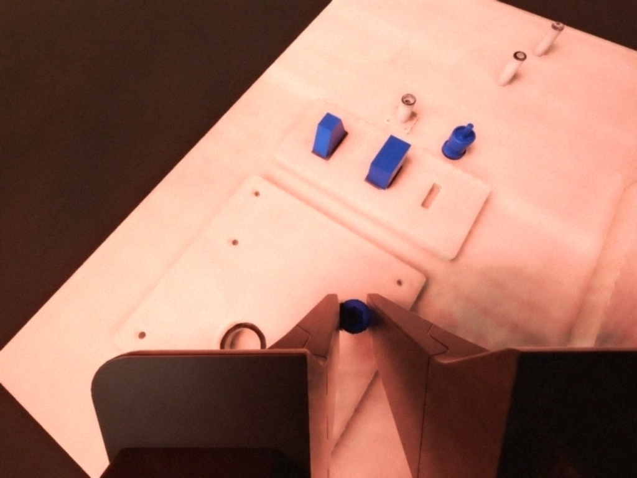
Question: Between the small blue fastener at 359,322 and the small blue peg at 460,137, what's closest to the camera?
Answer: small blue fastener

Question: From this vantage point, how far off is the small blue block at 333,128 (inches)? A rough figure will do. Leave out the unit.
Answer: 6

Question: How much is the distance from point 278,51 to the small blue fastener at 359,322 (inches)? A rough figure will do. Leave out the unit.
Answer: 8

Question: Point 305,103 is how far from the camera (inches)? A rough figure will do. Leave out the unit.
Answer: 7

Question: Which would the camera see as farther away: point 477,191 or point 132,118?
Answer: point 132,118

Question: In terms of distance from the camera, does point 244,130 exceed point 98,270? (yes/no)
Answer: yes

